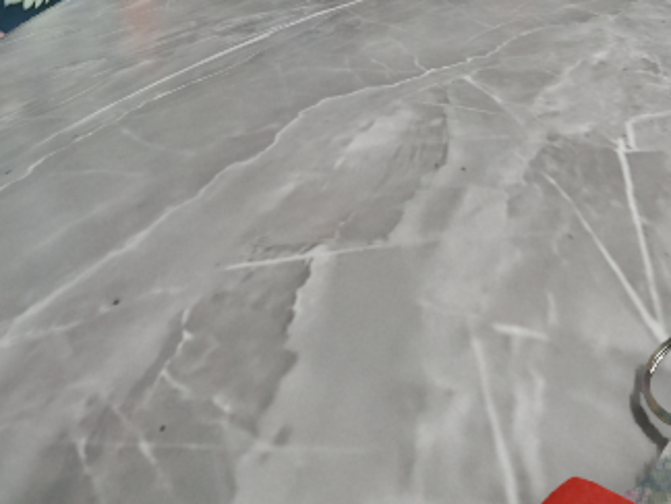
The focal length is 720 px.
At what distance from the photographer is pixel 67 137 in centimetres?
26.4

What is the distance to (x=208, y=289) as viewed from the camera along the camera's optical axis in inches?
6.46

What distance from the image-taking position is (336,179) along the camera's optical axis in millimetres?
199

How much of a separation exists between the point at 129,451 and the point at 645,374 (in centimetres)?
9.4

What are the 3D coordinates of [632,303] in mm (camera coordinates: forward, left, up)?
(138, -60, -10)

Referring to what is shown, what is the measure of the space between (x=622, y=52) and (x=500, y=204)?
134 millimetres

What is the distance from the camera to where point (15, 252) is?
0.196 metres

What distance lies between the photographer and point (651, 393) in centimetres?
11.2

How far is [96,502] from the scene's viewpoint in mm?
116

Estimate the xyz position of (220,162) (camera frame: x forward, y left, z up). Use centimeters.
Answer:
(22.0, 3.6, 2.7)

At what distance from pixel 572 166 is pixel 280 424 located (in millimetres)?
112

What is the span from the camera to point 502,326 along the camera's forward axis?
0.138 meters

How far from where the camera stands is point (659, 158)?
18.8 cm

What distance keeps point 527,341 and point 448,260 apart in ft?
0.106

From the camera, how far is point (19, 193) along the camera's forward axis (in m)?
0.230

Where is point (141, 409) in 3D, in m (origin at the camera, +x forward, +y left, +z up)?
(0.134, 0.038, -0.029)
